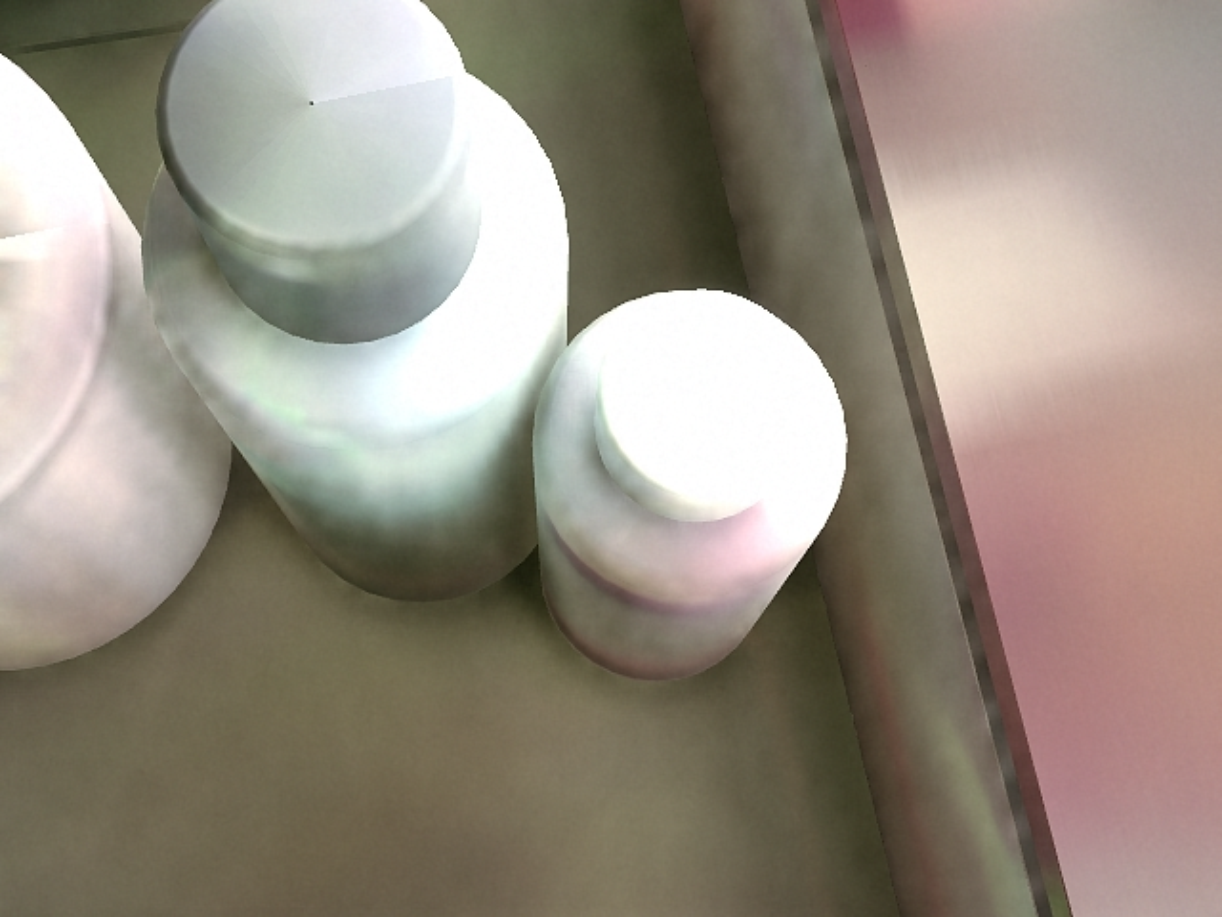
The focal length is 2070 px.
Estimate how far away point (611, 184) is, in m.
0.483
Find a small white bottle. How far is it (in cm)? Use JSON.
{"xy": [684, 426], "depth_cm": 29.8}
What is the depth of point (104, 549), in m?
0.394
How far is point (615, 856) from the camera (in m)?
0.451
